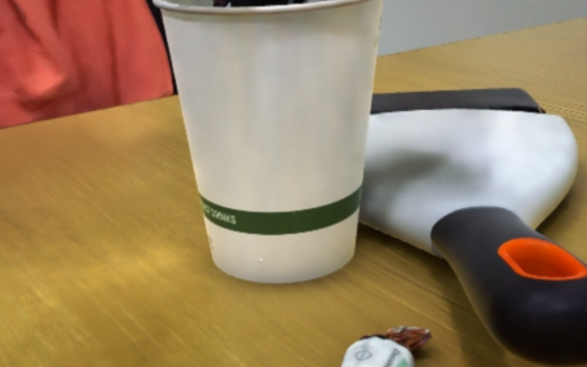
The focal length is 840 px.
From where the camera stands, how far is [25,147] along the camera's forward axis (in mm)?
502

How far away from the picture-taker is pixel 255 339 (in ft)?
0.942

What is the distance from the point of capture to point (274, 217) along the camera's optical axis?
0.310 meters

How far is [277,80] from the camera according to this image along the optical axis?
285 mm

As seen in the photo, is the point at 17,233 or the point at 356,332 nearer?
the point at 356,332

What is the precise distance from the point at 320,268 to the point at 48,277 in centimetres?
11.0

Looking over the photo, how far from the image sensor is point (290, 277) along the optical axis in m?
0.322

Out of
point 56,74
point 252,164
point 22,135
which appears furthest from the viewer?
point 56,74

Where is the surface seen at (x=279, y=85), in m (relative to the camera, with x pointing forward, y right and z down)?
(0.285, -0.005, -0.033)

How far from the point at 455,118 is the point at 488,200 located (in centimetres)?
10.1

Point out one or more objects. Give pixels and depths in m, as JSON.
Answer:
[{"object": "white paper cup", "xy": [274, 149], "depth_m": 0.297}]

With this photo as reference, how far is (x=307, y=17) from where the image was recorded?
0.277m

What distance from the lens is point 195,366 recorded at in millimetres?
273

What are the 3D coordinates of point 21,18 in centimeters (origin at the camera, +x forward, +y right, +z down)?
(73.0, -24.0, -14.5)

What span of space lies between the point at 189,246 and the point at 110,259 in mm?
34

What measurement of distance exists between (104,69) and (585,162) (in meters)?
0.457

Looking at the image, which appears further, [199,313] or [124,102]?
[124,102]

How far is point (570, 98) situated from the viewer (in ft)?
1.795
